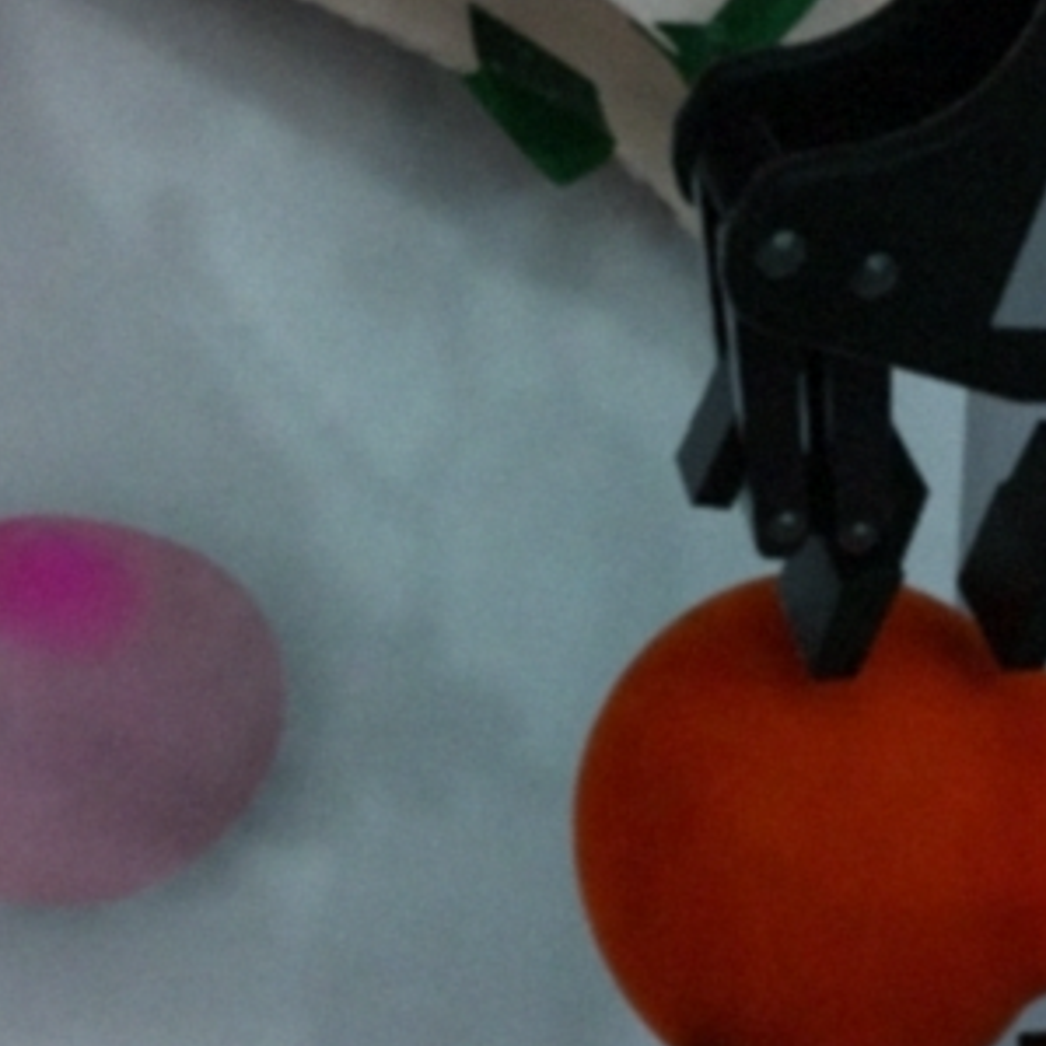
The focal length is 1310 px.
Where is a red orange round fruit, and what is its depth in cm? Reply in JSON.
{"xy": [897, 851], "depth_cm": 17.3}
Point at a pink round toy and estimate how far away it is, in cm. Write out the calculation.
Position in the image: (33, 648)
Opposite edges: (25, 905), (102, 521)
Apparent size = sqrt((102 - 25)^2 + (905 - 521)^2) = 392 px
True size: about 5.9 cm
Distance from the camera = focal length * true size / apparent size = 1310 * 5.9 / 392 = 19.7 cm
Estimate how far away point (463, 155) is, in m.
0.319
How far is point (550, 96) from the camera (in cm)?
29.0
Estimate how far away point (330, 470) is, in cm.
28.5
